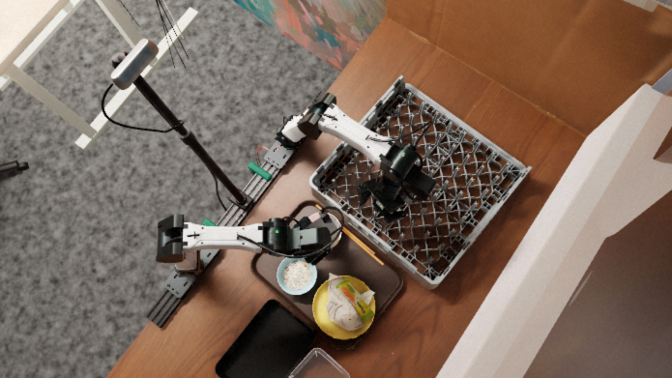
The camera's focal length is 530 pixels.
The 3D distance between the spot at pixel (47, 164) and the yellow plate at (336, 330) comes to 1.83 m.
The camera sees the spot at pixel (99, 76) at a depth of 2.71 m.
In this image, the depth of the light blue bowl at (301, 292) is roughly 1.58 m.
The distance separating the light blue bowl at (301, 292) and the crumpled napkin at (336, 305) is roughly 0.11 m.
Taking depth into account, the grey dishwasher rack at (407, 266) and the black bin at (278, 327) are 0.42 m apart.
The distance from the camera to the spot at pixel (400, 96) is 1.75 m.
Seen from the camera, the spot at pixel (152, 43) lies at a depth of 0.82 m.
